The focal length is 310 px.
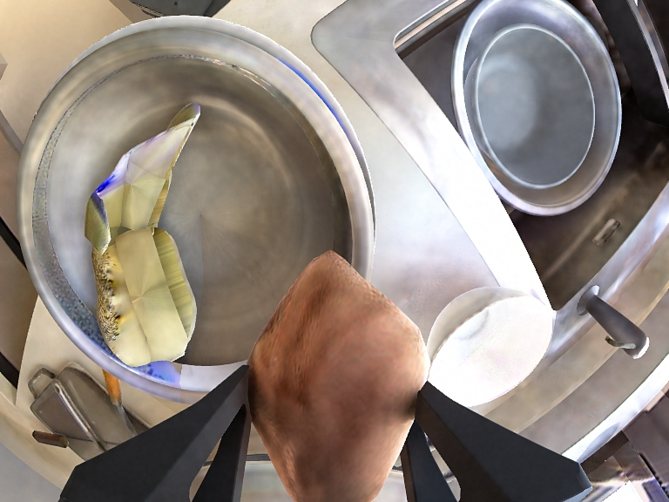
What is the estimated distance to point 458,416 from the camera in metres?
0.063

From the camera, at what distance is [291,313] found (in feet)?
0.304

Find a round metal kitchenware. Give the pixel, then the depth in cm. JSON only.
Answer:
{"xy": [522, 96], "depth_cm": 40.8}

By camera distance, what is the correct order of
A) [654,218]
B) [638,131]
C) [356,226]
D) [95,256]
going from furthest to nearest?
[638,131] → [654,218] → [95,256] → [356,226]

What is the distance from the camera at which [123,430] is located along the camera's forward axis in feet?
1.116

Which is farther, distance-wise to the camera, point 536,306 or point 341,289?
point 536,306

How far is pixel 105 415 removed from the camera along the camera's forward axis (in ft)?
1.067

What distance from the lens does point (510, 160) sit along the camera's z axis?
438 millimetres

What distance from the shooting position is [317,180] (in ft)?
0.634

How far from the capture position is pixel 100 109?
0.153 meters

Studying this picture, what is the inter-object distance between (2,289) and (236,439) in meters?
1.004

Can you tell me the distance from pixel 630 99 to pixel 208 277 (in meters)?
0.862

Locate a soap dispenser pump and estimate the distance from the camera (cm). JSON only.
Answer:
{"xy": [616, 326], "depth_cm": 25.7}

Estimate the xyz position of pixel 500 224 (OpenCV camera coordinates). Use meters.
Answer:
(0.160, -0.026, 0.268)

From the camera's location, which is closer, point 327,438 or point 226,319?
point 327,438

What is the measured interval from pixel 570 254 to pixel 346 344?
1.445ft

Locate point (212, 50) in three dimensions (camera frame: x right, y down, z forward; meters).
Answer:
(-0.059, -0.097, 0.120)

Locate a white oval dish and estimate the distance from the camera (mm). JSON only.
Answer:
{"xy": [492, 348], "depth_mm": 300}

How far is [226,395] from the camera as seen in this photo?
7.8cm

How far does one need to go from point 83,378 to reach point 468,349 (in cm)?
49.7

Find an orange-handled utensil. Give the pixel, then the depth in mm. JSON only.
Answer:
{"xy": [115, 383], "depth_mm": 286}
